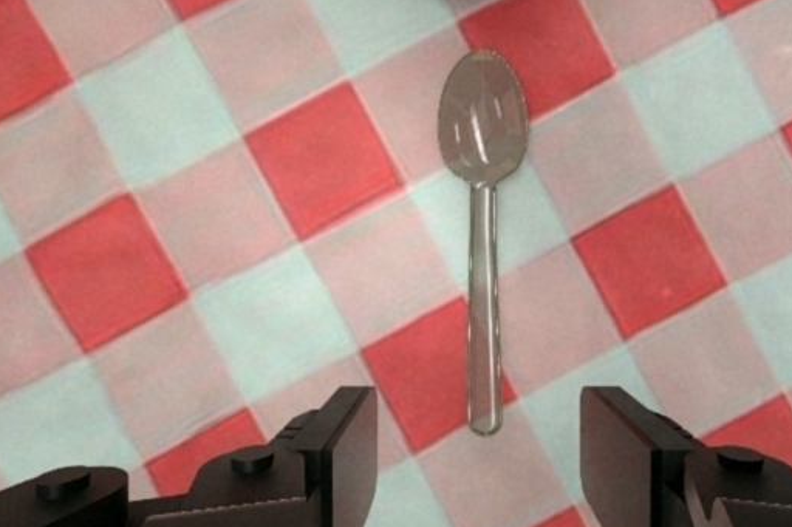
<question>how far do the fingers have to go forward to get to the metal spoon at (478,78)
I need it in mm.</question>
<answer>71</answer>
<question>Going by the picture from the wrist, should the gripper shift up or shift down to point at the metal spoon at (478,78)?</question>
<answer>up</answer>
